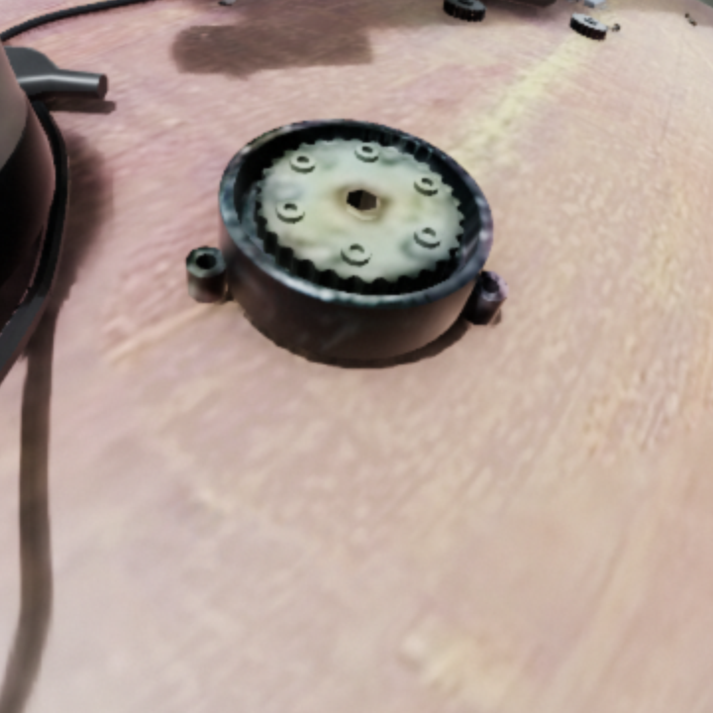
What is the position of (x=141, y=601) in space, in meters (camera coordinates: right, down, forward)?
(-0.029, 0.039, 0.073)

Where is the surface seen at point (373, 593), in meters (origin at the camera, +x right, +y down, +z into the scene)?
(0.005, 0.038, 0.081)

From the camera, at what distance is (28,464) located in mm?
78

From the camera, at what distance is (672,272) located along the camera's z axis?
0.135m

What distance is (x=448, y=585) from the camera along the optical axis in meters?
0.084

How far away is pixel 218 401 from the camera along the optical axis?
9.4 centimetres

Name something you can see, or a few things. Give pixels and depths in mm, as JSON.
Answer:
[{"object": "black gearbox", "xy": [369, 258], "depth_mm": 94}]

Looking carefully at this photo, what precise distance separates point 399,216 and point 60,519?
8.2cm

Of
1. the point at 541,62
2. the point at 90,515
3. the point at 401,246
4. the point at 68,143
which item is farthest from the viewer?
the point at 541,62

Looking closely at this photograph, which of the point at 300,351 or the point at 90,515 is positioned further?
the point at 300,351

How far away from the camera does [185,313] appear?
102mm

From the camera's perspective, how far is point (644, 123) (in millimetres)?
184

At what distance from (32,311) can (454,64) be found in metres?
0.173

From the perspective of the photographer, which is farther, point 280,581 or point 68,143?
point 68,143

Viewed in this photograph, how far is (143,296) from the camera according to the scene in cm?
10.2

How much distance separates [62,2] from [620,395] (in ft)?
0.847

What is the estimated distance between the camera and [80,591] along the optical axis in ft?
0.232

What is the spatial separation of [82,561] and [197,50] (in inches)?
6.61
